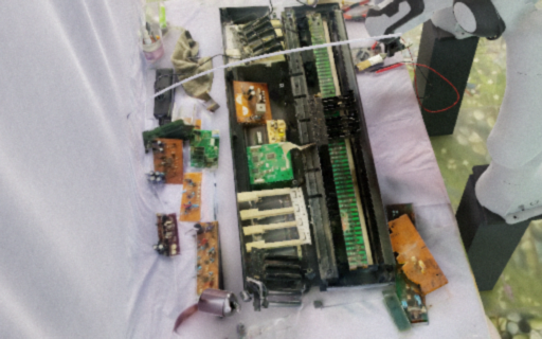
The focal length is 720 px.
Query: From the camera, how far is the black parallel slats at [273, 291]?
Result: about 5.8 feet
Query: what is distance of the short orange circuit board at [194, 191] to the camera
Result: about 6.5 feet
Query: From where the camera is, is pixel [353, 232] the more distant one compared to pixel [277, 23]? Return a boolean.
Result: false
Query: is pixel [323, 124] behind pixel [57, 295] depth-wise
Return a boolean.
Result: true
Query: Depth estimate for the dark purple circuit board at [172, 220], please.
Result: about 6.4 feet
